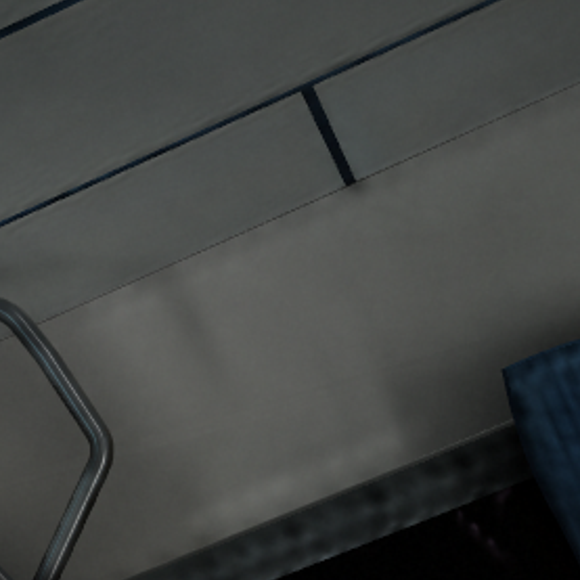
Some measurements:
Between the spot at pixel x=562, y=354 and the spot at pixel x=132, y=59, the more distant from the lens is the spot at pixel x=562, y=354.
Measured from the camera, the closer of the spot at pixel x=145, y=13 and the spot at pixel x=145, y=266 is the spot at pixel x=145, y=13.
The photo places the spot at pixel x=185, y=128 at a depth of 6.4 inches.
